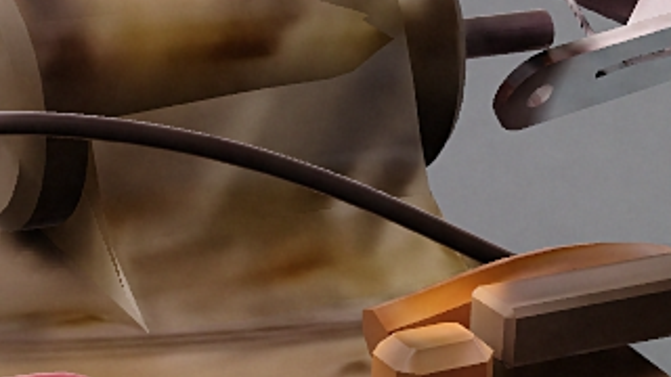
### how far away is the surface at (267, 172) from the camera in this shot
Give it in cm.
About 30.1 cm

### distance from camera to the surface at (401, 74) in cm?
About 32.2 cm

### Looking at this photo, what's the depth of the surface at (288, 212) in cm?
About 31.5 cm

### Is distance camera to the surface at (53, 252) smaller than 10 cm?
No

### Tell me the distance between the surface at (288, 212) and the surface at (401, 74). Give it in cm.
About 2.3 cm

